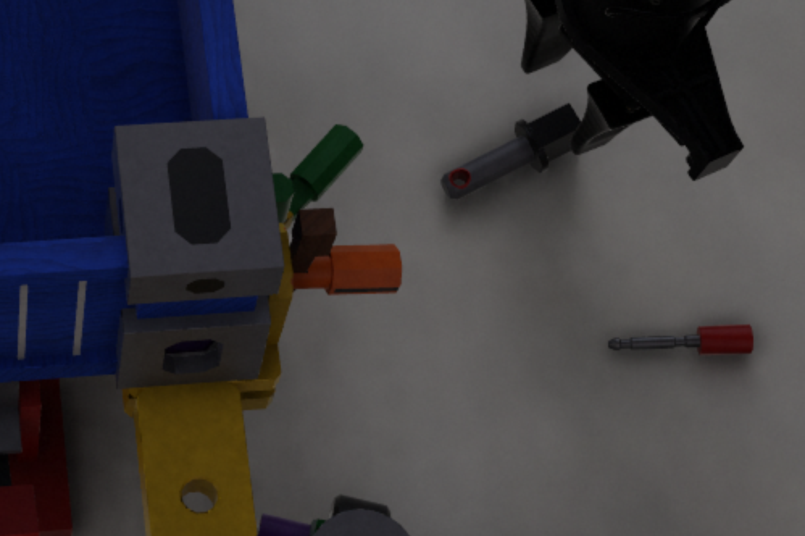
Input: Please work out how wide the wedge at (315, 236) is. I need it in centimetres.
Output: roughly 2 cm
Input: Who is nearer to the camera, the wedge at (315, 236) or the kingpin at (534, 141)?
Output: The wedge, I think.
